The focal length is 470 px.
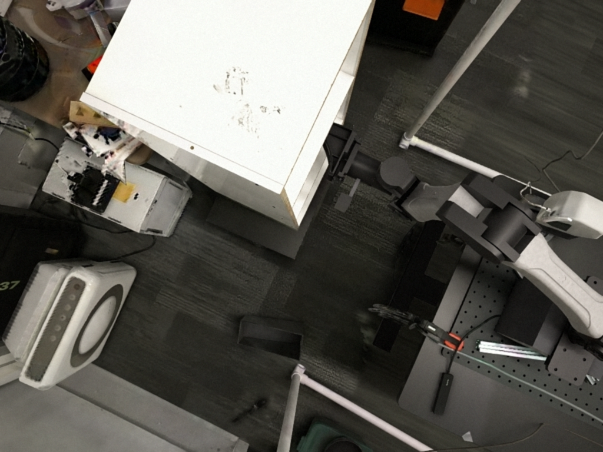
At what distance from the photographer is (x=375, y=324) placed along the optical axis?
1972 mm

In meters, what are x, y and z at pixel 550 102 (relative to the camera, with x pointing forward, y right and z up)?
(2.019, 1.073, 0.534)

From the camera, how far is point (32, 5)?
4.385 ft

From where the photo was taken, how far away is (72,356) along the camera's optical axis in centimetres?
163.4

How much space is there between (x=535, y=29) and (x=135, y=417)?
2.388 metres

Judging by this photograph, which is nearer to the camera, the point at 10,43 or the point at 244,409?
the point at 10,43

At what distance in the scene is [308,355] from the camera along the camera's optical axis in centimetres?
196.7

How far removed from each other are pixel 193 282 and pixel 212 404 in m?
0.515

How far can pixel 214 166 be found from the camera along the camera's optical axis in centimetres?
65.5

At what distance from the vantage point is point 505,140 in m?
2.011

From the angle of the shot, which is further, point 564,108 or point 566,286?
point 564,108

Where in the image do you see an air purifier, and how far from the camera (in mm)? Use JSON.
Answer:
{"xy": [86, 298], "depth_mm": 1541}

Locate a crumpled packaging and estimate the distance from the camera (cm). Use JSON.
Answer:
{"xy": [115, 148], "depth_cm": 130.1}

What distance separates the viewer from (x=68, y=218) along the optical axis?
6.614 ft

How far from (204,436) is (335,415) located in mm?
554

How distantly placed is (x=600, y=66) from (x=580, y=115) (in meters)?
0.237

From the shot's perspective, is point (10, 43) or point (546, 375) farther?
point (10, 43)

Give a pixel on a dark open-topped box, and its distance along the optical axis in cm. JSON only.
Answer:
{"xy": [252, 326], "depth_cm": 197.5}

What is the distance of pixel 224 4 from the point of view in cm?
62.7

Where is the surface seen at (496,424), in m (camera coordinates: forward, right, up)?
(1.074, 0.448, -0.454)
